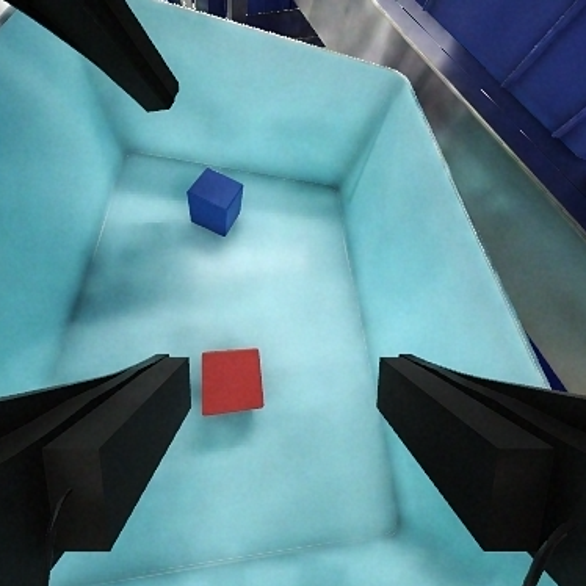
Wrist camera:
Relative to my fingers, the blue cube at (223,195) is on my left.
With respect to the fingers, the red cube at (226,373) is located on the left.
The approach-axis offset between the TCP and the red cube at (226,373) is 1.4 in.
In the comparison of point (94,368) and point (566,215), the gripper's nearest is point (94,368).
Looking down the gripper's axis, the fingertips are behind the blue cube at (223,195) by 4.0 in.
